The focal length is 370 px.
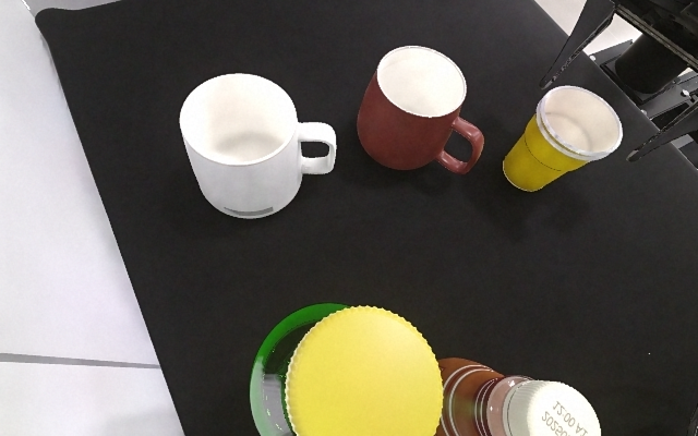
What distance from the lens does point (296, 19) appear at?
44.5cm

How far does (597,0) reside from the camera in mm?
286

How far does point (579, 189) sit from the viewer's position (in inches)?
15.70

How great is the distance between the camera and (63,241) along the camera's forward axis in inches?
8.57

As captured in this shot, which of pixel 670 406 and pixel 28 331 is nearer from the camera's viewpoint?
pixel 28 331

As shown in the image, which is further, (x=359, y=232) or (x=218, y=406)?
(x=359, y=232)

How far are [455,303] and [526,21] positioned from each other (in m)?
0.413

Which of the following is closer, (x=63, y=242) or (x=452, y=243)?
(x=63, y=242)

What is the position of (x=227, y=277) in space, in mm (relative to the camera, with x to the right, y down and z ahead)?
(-104, 51, 312)

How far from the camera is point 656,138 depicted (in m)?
0.292

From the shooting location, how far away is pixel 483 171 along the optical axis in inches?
15.40

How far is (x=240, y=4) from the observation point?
0.442 m

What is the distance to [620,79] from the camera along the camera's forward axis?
509 mm

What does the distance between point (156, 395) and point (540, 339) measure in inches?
12.27

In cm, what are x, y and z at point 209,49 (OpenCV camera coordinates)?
(-15.5, -18.8, 40.8)

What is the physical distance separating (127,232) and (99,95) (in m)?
0.156

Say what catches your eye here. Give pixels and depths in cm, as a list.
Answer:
- red mug (392, 107): 30.1 cm
- yellow paper cup (548, 161): 33.2 cm
- white mug (228, 119): 33.0 cm

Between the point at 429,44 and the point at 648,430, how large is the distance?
449mm
